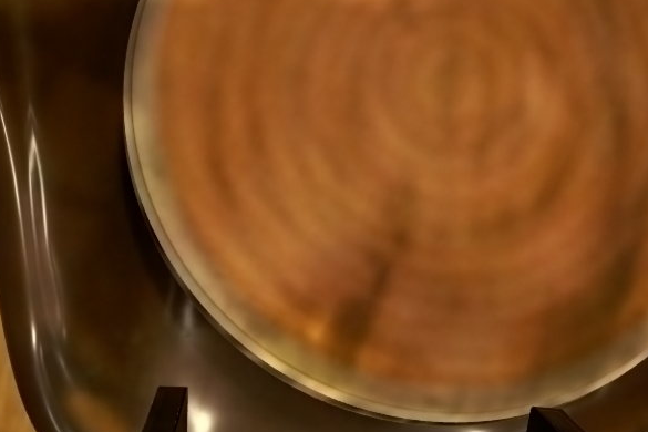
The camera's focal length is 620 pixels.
fingertip-nearest of the spot at pixel x=595, y=423, the spot at pixel x=526, y=250: The spot at pixel x=526, y=250.
camera-to-round tree-stump cushion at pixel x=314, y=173 distance: 31.5cm.
range to the spot at pixel x=58, y=232 from gripper tips: 25.7cm.
wrist image vertical delta from the gripper axis to the round tree-stump cushion: Up: 5.1cm.
